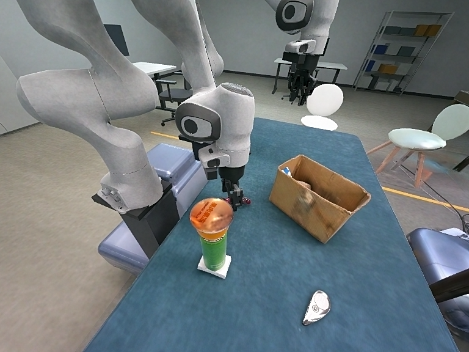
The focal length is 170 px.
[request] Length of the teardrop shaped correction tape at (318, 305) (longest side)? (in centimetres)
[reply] 6.9 cm.
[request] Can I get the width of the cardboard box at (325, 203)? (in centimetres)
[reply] 23.9 cm.
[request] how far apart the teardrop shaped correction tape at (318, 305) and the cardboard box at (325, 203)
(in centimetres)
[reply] 23.8 cm.
